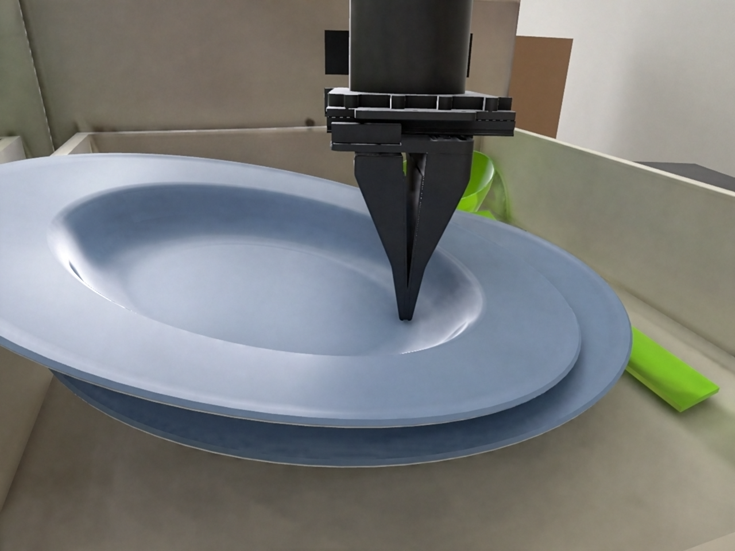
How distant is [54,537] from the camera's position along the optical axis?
0.15 m

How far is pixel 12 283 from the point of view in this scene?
0.14m

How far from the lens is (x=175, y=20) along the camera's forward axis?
352mm

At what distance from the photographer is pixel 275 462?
5.11 inches

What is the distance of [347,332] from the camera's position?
218 millimetres

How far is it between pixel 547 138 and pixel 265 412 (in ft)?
1.12

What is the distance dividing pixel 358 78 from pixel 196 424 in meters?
0.17

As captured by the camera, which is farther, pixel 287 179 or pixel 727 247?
pixel 287 179

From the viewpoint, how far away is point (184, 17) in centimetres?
35.4

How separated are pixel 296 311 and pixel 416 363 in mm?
85

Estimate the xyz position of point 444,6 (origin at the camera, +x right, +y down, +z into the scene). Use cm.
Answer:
(3.3, -11.4, 21.1)

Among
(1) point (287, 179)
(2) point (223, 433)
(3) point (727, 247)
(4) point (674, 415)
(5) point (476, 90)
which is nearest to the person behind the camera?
(2) point (223, 433)

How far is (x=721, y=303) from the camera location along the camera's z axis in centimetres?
25.2

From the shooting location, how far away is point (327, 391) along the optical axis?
0.13m

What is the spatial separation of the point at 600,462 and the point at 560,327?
0.169 ft

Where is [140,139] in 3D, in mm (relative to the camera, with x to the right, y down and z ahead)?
(-166, -99, 367)

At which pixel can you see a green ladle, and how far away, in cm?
(684, 390), 21.1 cm

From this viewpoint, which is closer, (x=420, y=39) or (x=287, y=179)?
(x=420, y=39)
